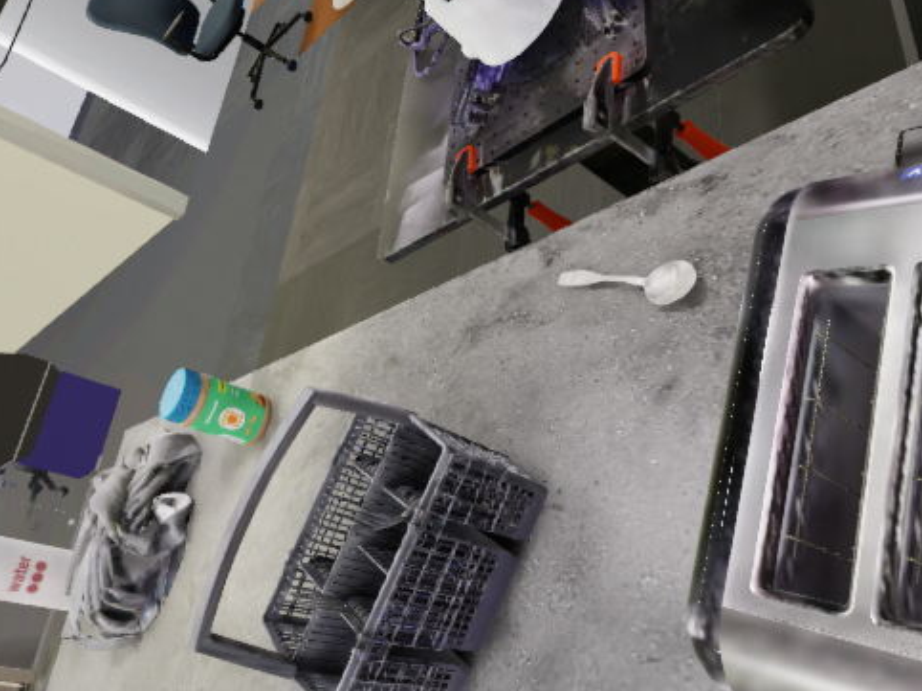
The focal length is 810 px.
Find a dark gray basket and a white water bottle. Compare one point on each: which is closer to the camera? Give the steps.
Dark gray basket: at (400, 577), depth ≈ 60.4 cm
White water bottle: at (29, 573), depth ≈ 126.4 cm
Depths: 60.4 < 126.4
Closer to the camera: dark gray basket
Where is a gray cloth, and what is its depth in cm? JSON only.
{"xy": [132, 563], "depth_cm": 118.3}
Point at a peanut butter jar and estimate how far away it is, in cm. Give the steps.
Location: (228, 416)
Opposite edges: (197, 401), (267, 427)
Size in pixels = √((267 − 197)² + (427 − 401)²) = 75 px
Real size ≈ 10.3 cm
Depth = focal length × real size / size in pixels = 810 × 10.3 / 75 = 111.2 cm
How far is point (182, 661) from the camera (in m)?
1.04
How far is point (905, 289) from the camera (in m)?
0.32
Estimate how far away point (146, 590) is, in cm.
117.3
